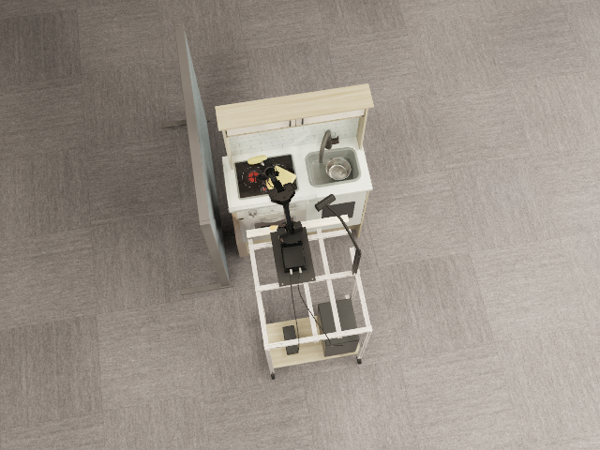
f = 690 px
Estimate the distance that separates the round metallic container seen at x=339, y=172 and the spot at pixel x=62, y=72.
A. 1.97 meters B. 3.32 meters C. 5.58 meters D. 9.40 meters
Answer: A.
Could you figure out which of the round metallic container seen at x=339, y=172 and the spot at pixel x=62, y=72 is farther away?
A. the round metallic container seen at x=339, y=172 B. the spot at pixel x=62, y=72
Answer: B.
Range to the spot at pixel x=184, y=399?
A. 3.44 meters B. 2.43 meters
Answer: A.
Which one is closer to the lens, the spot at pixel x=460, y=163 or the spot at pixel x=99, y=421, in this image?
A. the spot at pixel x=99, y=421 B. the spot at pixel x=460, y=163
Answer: A.
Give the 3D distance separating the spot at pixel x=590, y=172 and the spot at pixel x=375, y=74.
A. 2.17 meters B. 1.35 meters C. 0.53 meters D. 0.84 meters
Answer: B.
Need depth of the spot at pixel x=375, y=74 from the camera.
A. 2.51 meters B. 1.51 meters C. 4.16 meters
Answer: C.
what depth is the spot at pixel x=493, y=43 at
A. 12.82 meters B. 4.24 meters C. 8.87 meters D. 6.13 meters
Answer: B.
